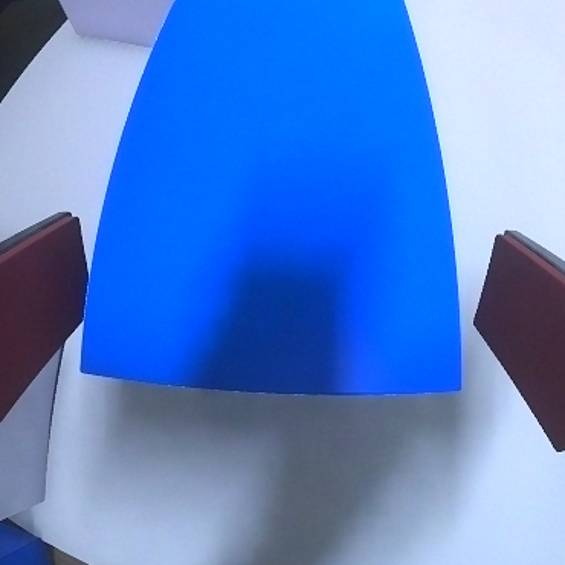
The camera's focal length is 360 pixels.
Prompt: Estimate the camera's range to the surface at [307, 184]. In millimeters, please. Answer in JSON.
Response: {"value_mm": 69}

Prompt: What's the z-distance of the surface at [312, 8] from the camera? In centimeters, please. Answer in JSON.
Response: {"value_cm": 8.3}

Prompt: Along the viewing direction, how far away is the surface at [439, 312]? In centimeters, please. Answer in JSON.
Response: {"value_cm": 6.2}

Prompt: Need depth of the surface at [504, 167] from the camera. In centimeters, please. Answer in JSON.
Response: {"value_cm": 17.7}

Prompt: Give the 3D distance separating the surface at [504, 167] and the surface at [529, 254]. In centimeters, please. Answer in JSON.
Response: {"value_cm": 15.7}

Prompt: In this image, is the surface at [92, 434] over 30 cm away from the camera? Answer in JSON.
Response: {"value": false}

